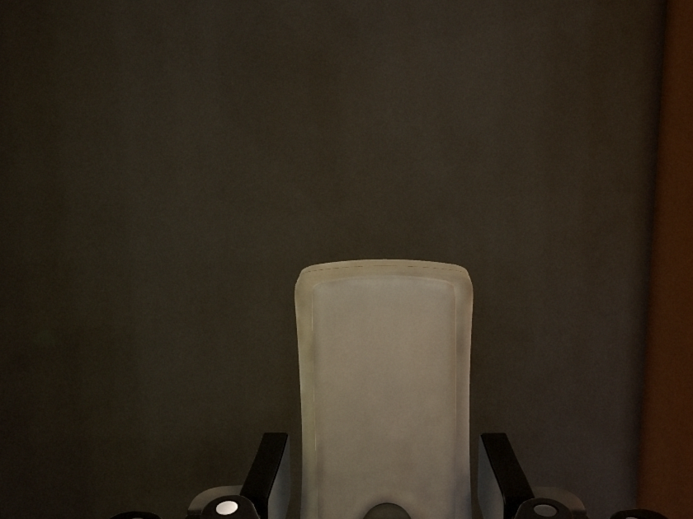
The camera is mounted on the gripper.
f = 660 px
The image puts the white remote at (417, 460) at a depth of 16.8 centimetres.
Relative to the camera, the spot at pixel (196, 334) sits at a depth of 29.5 centimetres.
Looking through the camera, the spot at pixel (455, 184) is about 28.0 centimetres away.
The 3D distance between the spot at pixel (455, 184) and the white remote at (417, 460) comes to 14.2 centimetres.
As the crow flies, the spot at pixel (196, 334) to the spot at pixel (524, 248) is 14.8 centimetres.
Between the spot at pixel (252, 212) and the spot at pixel (148, 455), the distance is 12.2 centimetres.
